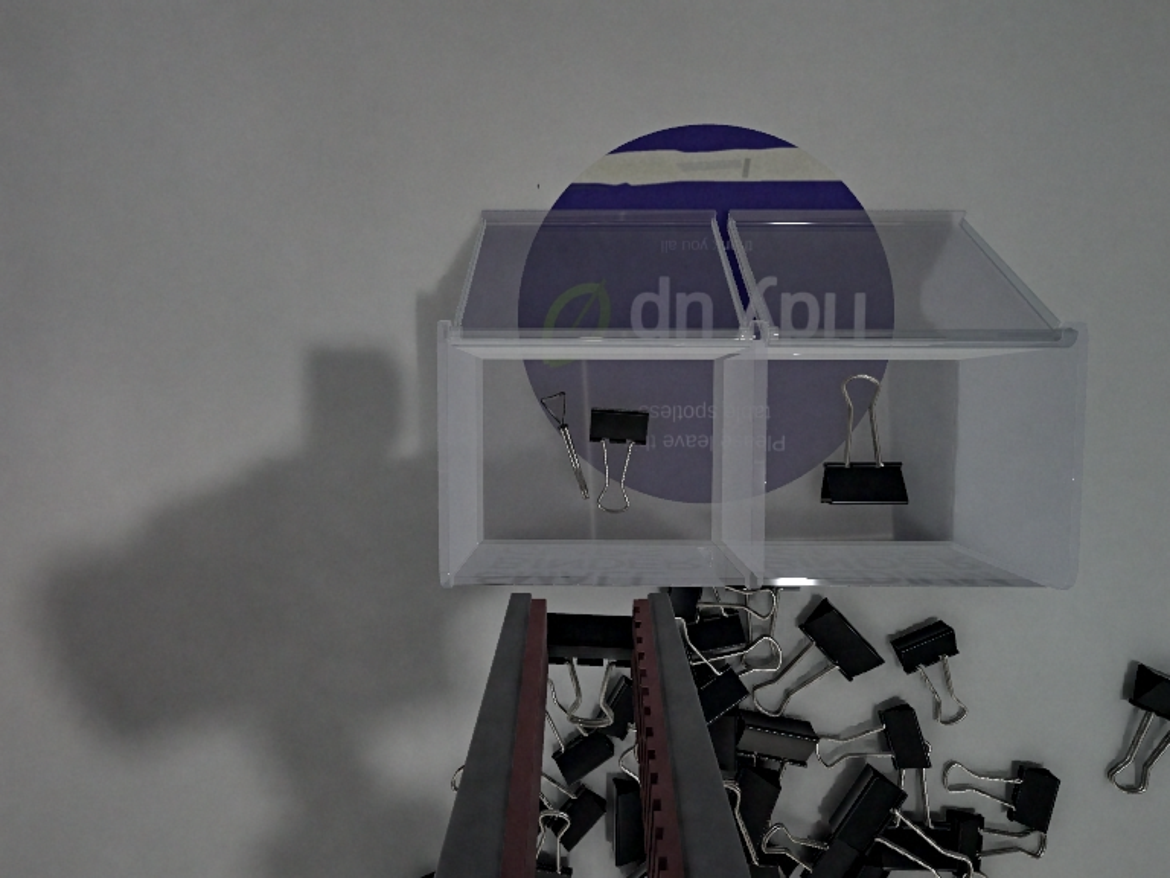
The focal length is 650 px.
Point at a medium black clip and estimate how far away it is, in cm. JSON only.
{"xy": [834, 633], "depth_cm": 21.9}
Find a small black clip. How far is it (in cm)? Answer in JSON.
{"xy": [579, 761], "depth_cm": 22.3}
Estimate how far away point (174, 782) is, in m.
0.232
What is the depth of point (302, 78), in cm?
21.8
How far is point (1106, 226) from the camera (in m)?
0.219
